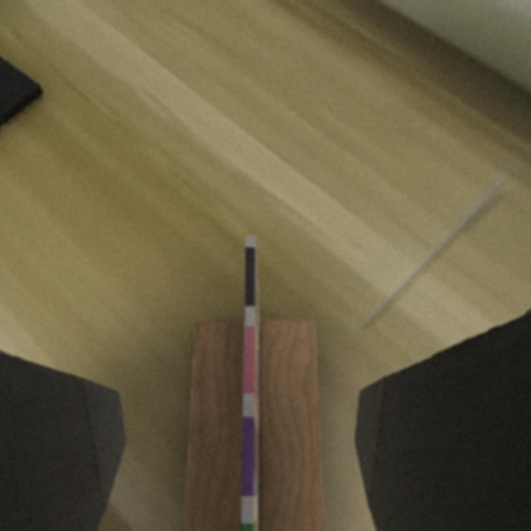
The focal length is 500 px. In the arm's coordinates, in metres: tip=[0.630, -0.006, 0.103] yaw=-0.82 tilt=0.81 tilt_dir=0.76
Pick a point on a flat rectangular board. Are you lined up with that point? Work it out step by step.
Flat rectangular board: pixel (246, 498)
Going straight down, the gripper lands at: (248, 419)
Gap right in the picture ≈ -0.001 m
Gap up in the picture ≈ -0.018 m
Picture right, in the arm's axes = (cos(yaw), sin(yaw)) = (cos(-0.82), sin(-0.82)) = (0.682, -0.731)
Picture up, in the arm's axes = (-sin(yaw), cos(yaw)) = (0.731, 0.682)
Move = gap right × picture right + gap up × picture up = -0.001 × (0.682, -0.731) + (-0.018) × (0.731, 0.682) = (-0.014, -0.012) m
Target = tip + move = (0.630, -0.006) + (-0.014, -0.012) = (0.616, -0.018) m
Distance to move = √((-0.014)² + (-0.012)²) = 0.018 m
Lined up (within 0.02 m)? 0.018 < 0.02, so yes
